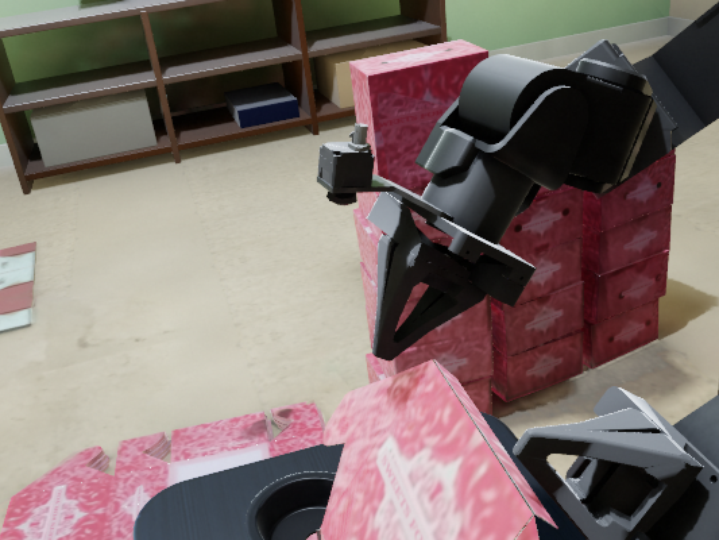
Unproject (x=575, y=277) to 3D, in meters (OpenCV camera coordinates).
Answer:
(0.311, 0.011, 1.114)

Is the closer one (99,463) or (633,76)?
(633,76)

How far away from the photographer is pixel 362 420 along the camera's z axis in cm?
52.9

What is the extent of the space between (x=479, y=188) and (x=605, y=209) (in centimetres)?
68.9

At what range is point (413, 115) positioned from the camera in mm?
855

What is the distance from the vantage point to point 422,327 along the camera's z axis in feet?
1.63

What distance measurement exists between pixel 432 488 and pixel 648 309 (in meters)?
0.89

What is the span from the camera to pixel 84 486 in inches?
40.94

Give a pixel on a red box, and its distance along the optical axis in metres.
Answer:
(656,223), 1.151 metres

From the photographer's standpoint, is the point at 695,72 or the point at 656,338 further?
the point at 656,338

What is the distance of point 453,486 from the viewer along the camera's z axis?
415 mm

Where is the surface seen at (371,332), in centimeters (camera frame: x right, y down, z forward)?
(1.8, 9.3, 113.5)

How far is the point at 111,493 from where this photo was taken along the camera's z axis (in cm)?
102.2

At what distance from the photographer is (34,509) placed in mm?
1009

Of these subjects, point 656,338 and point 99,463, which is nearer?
point 99,463

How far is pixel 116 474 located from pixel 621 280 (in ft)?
2.57

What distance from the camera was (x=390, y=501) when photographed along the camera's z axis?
0.46 metres

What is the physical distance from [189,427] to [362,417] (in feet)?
2.19
